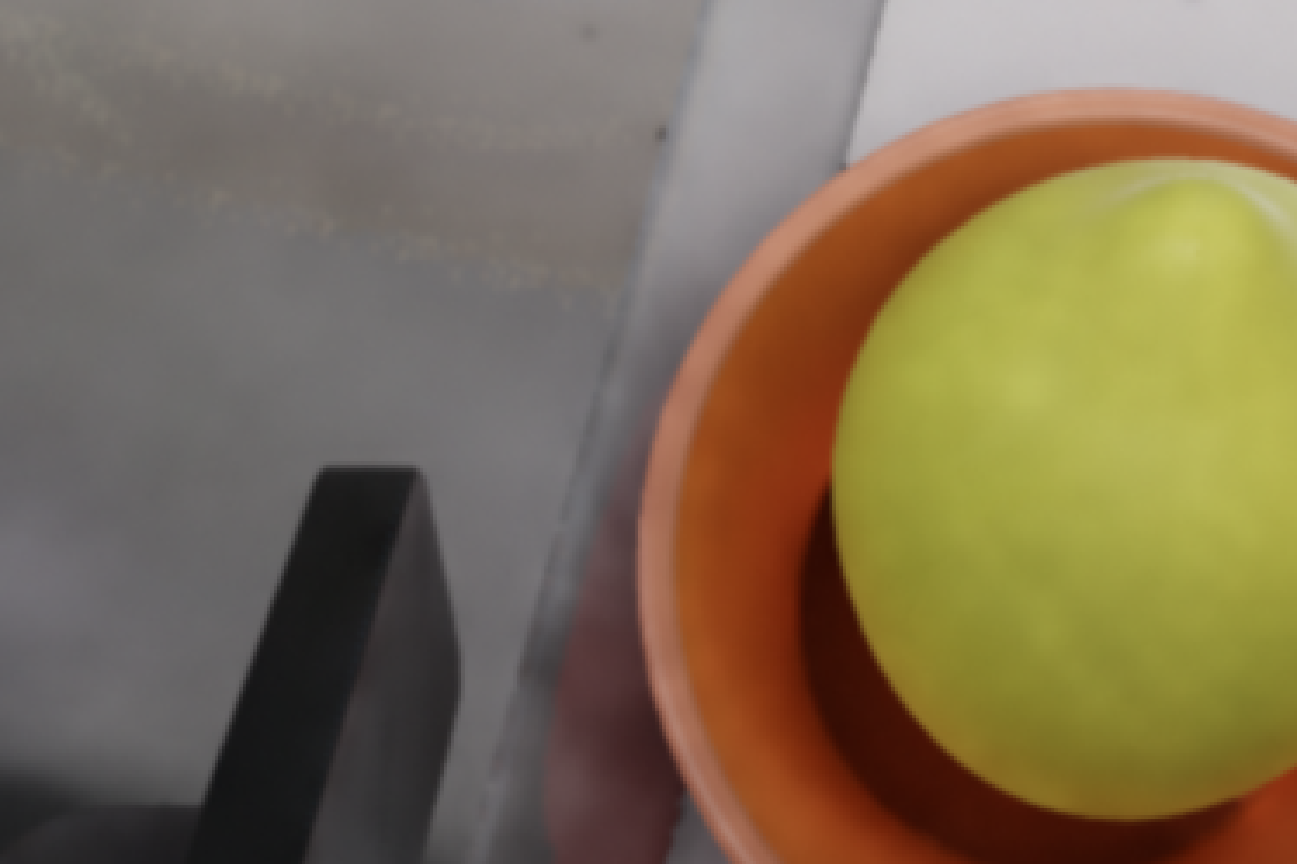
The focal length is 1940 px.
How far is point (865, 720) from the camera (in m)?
0.149
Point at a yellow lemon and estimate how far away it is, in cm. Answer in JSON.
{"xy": [1250, 477], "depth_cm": 10.0}
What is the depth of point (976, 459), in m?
0.105
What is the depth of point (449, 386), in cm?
22.5
